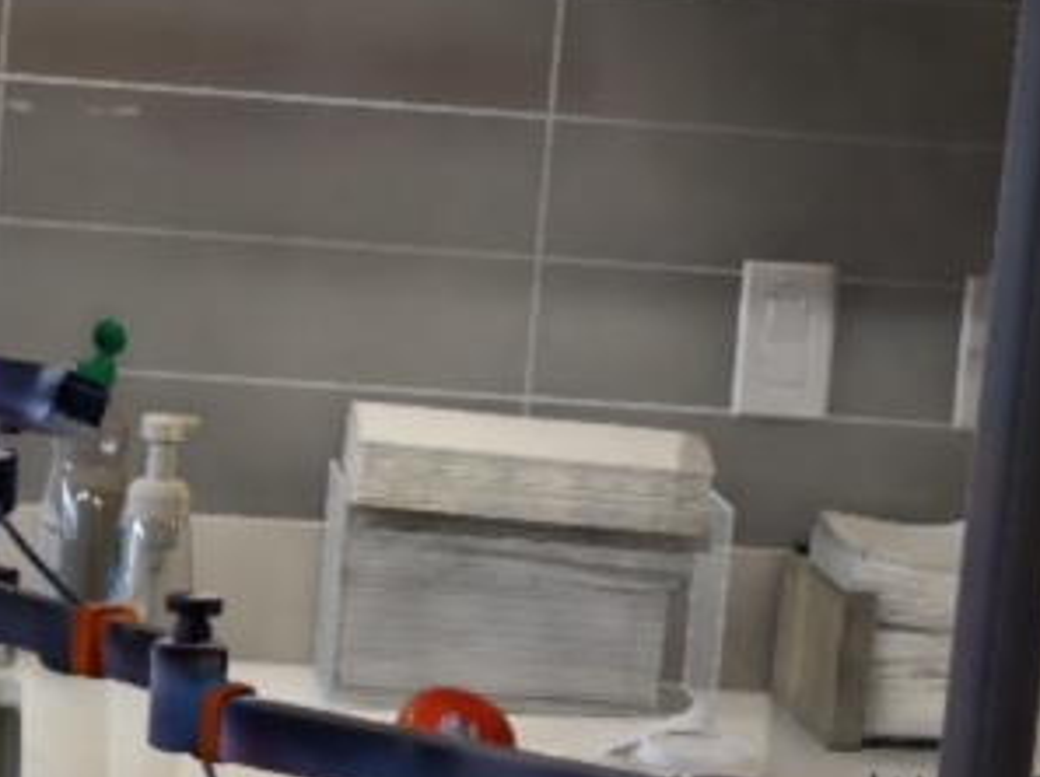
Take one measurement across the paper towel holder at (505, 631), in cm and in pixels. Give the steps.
True size ≈ 28.3 cm
Edges: (322, 578), (724, 612)
Size in pixels = sqrt((724 - 322)^2 + (612 - 578)^2) = 403 px
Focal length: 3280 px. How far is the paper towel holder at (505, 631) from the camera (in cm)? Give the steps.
Depth = focal length * true size / size in pixels = 3280 * 28.3 / 403 = 230.3 cm
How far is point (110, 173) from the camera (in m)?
2.35
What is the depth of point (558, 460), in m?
2.27
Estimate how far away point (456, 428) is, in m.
2.28
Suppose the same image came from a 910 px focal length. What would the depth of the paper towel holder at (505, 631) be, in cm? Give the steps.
Depth = focal length * true size / size in pixels = 910 * 28.3 / 403 = 63.9 cm
